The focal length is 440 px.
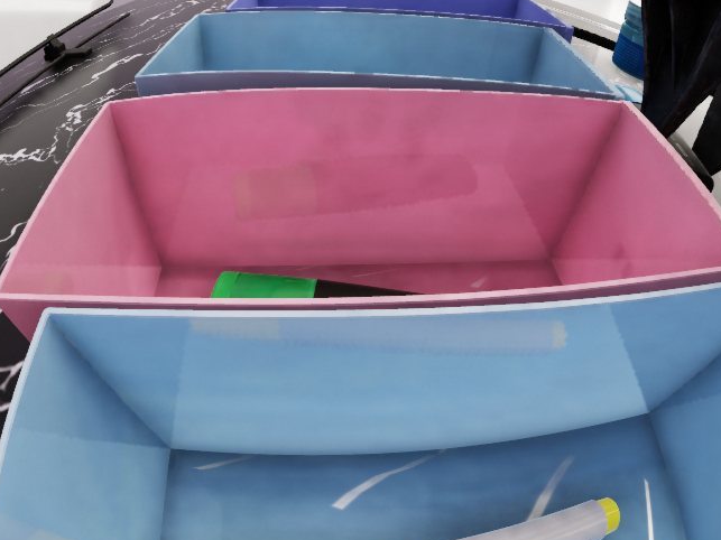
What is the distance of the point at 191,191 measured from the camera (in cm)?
13.8

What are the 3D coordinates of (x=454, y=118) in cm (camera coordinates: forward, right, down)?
(12.6, 2.8, -4.5)

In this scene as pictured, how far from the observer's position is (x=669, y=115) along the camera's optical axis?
0.142 meters

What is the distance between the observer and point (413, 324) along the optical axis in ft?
0.226

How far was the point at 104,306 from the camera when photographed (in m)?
0.067

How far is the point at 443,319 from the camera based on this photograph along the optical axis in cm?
6.9

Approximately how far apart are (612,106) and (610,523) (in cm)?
12.8

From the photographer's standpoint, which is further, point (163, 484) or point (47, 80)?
point (47, 80)

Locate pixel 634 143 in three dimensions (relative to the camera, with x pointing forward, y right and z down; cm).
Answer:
(12.0, 8.8, -4.0)

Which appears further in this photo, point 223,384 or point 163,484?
point 163,484

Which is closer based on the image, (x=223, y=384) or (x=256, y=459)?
(x=223, y=384)

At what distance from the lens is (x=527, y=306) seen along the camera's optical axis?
0.069 meters

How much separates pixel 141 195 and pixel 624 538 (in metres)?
0.192

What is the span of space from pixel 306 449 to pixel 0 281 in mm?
89

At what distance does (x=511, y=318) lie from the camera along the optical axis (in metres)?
0.070

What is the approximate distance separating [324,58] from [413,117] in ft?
0.297

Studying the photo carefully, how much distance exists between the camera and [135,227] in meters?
0.137
